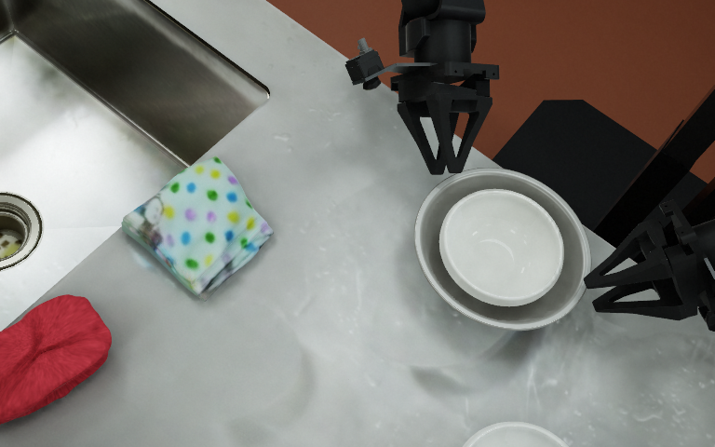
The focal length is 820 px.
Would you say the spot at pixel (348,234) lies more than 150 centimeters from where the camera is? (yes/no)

No.

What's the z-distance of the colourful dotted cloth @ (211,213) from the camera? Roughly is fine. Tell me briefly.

Looks like 79 centimeters.

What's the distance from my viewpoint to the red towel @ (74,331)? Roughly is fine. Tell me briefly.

It's about 71 centimeters away.

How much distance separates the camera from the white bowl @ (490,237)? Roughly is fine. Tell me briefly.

It's 85 centimeters away.

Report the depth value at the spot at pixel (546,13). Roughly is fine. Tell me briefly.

Estimated at 218 centimeters.

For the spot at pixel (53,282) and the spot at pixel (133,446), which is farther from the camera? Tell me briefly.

The spot at pixel (53,282) sits farther back.

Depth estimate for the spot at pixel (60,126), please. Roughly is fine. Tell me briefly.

It's roughly 118 centimeters from the lens.

